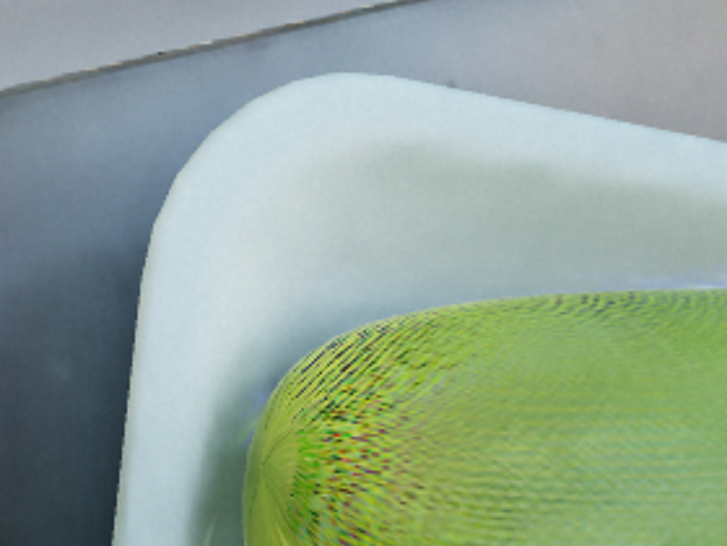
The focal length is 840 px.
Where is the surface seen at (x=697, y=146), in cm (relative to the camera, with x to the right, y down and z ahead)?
(3.5, -1.4, 9.9)

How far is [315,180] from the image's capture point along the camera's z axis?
0.259ft

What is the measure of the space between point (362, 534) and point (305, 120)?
0.035 meters

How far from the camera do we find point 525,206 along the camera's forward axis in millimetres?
94

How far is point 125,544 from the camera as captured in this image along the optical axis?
0.228ft

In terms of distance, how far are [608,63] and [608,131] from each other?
5.4 cm

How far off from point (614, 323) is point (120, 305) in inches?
2.16

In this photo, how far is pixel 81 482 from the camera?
9.6cm

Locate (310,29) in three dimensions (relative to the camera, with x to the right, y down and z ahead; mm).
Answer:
(-8, -33, 115)

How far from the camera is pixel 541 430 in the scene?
0.222 ft

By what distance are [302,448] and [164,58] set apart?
0.059 m

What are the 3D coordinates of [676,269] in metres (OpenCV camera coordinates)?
(0.037, 0.000, 0.113)

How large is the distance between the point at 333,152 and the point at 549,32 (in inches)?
2.78

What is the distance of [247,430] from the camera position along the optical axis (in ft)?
0.283

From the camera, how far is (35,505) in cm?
9.3

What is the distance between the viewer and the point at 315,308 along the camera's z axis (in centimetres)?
9.3

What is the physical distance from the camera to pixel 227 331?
77 millimetres
